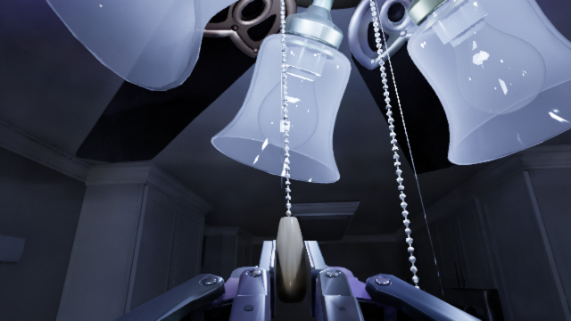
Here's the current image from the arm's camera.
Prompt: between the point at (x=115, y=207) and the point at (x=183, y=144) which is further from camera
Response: the point at (x=115, y=207)

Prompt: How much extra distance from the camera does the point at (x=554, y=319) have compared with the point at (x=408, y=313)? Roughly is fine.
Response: 1.2 m

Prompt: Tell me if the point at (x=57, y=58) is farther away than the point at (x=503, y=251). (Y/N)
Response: N

